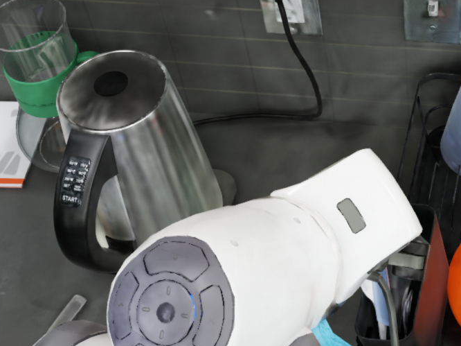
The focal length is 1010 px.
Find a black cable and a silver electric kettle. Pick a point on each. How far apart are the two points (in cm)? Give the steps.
Black cable: at (289, 117), depth ~ 129.0 cm
Silver electric kettle: at (126, 144), depth ~ 101.2 cm
Gap in the image plane ~ 15.1 cm
Depth gap = 129.0 - 101.2 = 27.8 cm
Distance = sqrt(gap in the image plane**2 + depth gap**2) = sqrt(15.1**2 + 27.8**2) = 31.6 cm
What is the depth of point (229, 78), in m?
1.267
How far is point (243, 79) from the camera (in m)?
1.264
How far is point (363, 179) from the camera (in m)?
0.619
